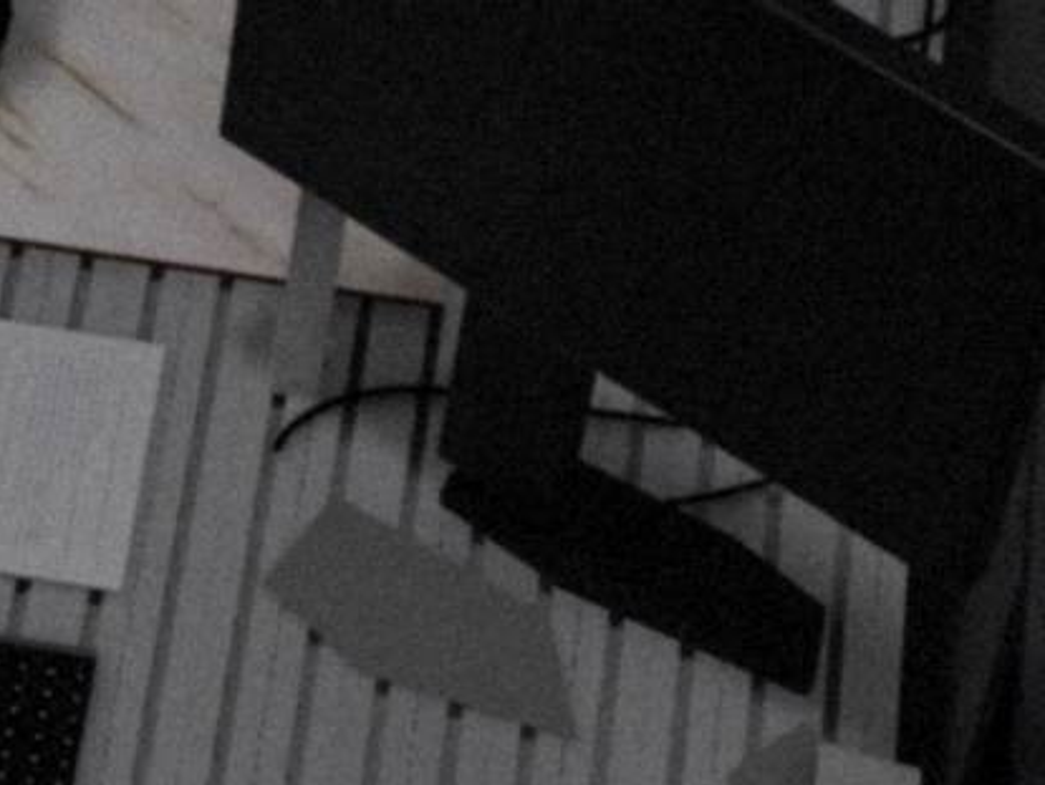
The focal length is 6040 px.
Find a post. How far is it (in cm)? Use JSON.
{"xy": [304, 326], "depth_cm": 370.3}
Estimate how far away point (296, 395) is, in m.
3.748
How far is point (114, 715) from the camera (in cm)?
356.7
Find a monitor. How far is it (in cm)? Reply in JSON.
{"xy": [634, 200], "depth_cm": 338.9}
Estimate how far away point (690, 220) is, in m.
3.369
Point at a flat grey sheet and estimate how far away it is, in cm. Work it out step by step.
Position in the image: (382, 609)
Edge pixels: (288, 550), (569, 708)
Apparent size = √((569 - 288)² + (708 - 550)²) = 322 px
Real size ≈ 20.1 cm
Depth = focal length × real size / apparent size = 6040 × 20.1 / 322 = 377.0 cm
